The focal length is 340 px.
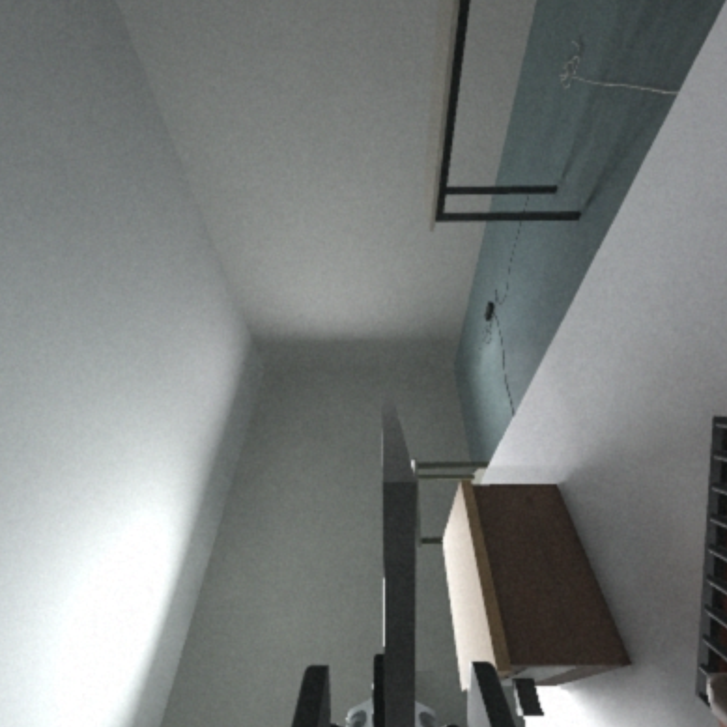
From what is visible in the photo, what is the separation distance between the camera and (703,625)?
147 millimetres

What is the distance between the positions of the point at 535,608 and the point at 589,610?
0.06m

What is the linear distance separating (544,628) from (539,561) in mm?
65

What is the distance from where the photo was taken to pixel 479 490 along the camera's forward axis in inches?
16.25

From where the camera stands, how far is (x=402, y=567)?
0.06m

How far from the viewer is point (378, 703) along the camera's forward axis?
0.404ft

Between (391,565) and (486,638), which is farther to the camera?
(486,638)

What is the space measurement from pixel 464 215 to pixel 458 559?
165.2cm

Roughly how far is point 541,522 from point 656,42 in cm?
177.9

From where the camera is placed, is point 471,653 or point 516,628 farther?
point 471,653

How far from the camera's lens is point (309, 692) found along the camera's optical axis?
0.246 feet

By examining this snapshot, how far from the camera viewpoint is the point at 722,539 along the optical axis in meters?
0.14

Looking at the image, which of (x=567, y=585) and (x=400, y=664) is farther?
(x=567, y=585)

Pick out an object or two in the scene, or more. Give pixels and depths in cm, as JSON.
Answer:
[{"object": "side table", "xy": [443, 118], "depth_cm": 144.0}, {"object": "slate", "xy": [397, 567], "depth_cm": 6.3}, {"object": "cabinet", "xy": [503, 589], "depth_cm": 32.0}]

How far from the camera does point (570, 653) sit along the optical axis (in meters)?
0.27

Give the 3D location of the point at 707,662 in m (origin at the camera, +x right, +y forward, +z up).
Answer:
(0.178, 0.142, -0.155)

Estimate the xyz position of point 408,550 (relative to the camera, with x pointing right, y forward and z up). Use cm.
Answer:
(1.0, 6.3, -3.9)

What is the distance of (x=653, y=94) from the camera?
1.26 m
